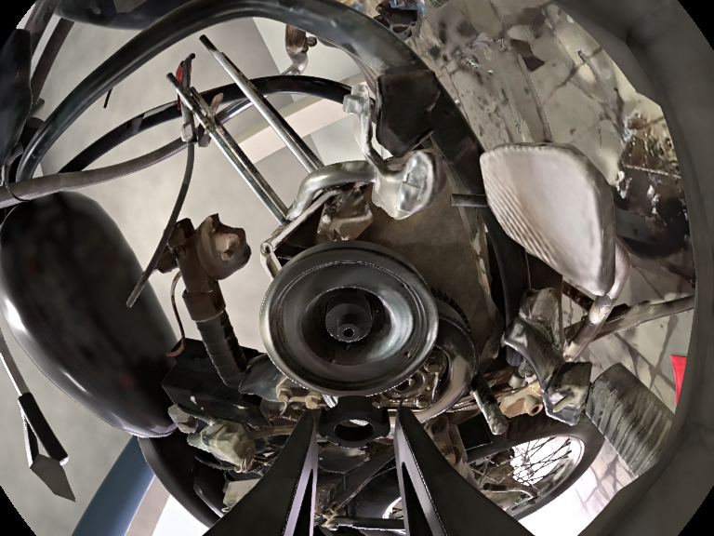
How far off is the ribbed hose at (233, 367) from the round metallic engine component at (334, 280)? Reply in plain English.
Just about 21.4 cm.

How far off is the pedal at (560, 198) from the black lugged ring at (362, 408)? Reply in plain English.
Just about 8.2 cm.

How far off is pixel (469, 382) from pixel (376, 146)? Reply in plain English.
Just about 144.5 cm.

